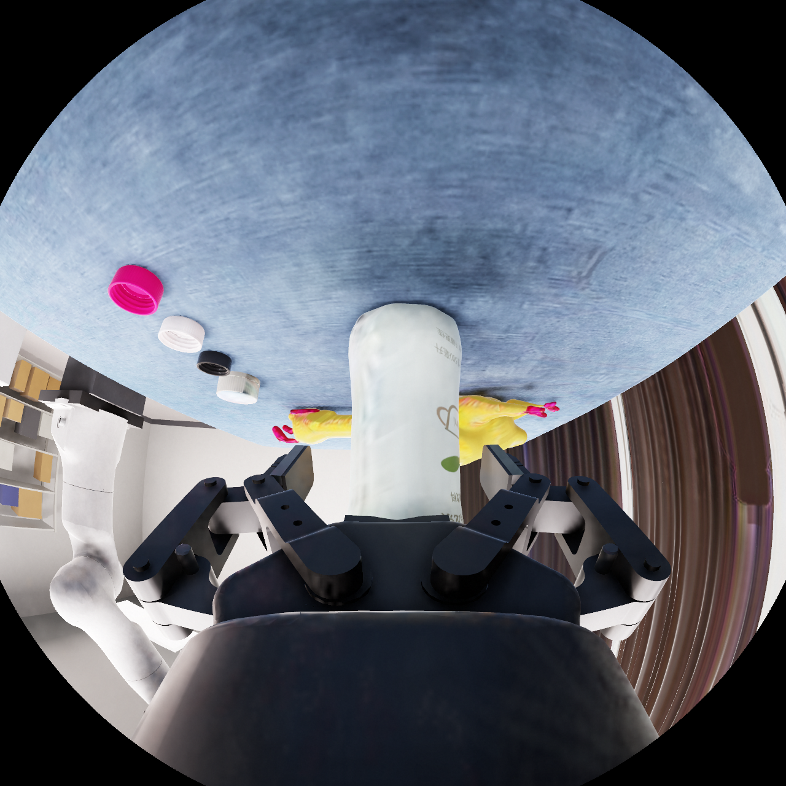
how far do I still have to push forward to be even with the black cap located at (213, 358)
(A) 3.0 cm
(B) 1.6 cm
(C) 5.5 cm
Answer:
C
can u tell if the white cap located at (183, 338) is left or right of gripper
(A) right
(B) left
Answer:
B
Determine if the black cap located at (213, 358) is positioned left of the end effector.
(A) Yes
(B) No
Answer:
A
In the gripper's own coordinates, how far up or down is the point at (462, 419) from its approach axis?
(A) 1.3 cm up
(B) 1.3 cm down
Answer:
B
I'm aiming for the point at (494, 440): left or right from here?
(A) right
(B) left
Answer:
A
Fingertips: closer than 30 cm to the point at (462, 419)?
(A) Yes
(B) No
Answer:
A
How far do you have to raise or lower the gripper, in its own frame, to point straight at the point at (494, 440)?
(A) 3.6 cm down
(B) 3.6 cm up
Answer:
A
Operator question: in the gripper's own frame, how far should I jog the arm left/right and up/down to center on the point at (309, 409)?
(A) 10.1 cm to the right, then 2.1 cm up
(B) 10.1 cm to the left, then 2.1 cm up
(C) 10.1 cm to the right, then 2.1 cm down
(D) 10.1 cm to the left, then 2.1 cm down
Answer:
D
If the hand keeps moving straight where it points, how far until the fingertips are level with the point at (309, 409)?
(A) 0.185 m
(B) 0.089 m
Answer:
A
